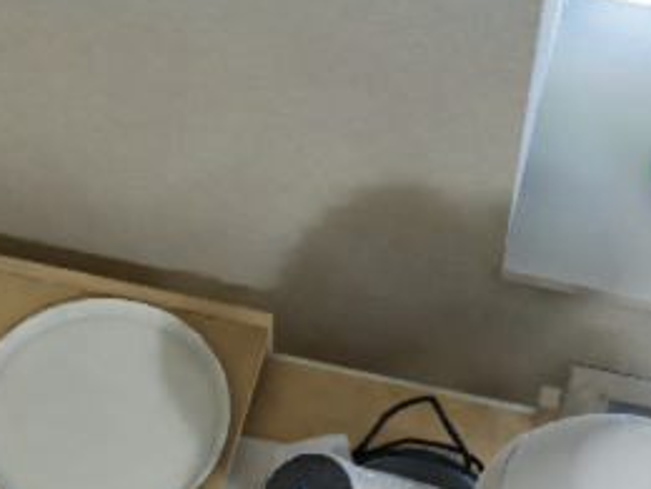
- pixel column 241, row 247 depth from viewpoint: 2.30 m.
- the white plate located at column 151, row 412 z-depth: 2.13 m.
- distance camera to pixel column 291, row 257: 2.29 m.
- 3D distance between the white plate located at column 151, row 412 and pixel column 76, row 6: 0.42 m.
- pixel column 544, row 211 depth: 2.23 m.
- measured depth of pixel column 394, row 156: 2.11 m.
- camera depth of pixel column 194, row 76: 2.08 m.
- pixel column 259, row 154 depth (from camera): 2.16 m.
